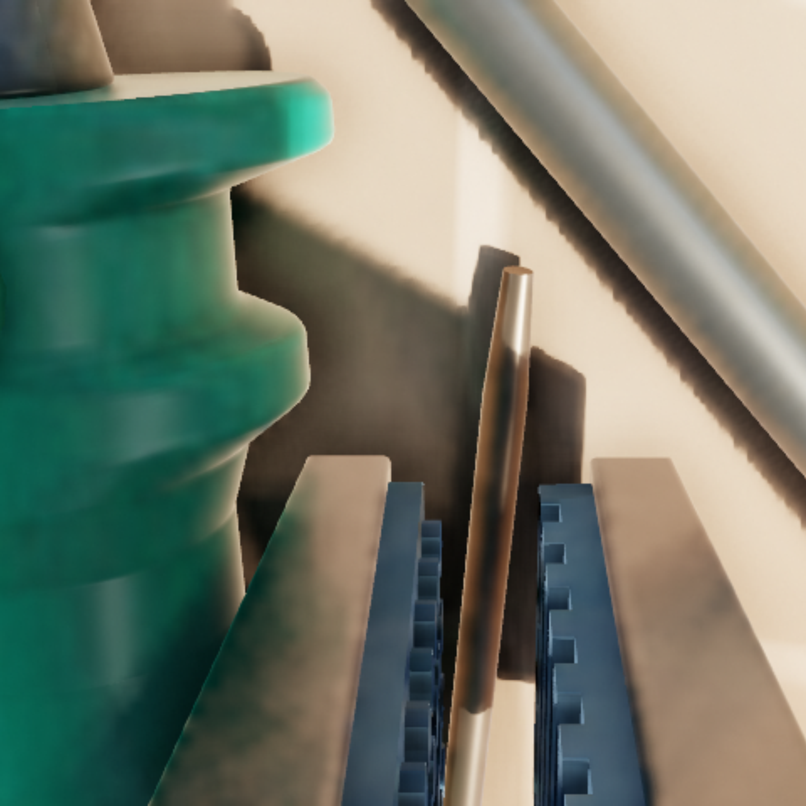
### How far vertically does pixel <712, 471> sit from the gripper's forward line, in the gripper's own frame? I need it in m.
up 0.008

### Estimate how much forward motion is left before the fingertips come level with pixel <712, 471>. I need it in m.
0.009

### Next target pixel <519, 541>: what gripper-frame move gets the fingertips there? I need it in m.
right 0.002, up 0.002, forward 0.011

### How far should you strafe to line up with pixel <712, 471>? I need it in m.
right 0.014

